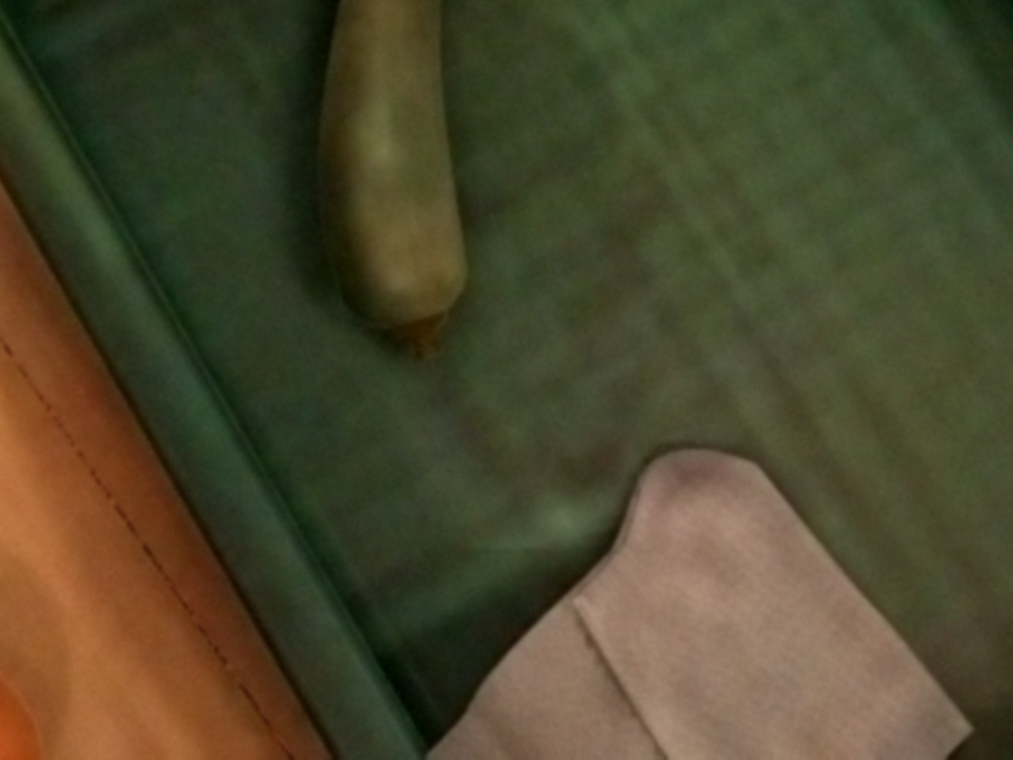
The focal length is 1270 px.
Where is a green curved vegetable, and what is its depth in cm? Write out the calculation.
Pixel: (390, 173)
Endpoints: (317, 163), (449, 152)
Span in the image = √((449 − 317)² + (163 − 152)²) = 132 px
Physical span ≈ 3.1 cm
Depth = focal length × physical span / span in the image = 1270 × 3.1 / 132 = 29.8 cm
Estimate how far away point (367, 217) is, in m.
0.287
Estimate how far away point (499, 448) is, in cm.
31.4
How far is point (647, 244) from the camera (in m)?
0.328
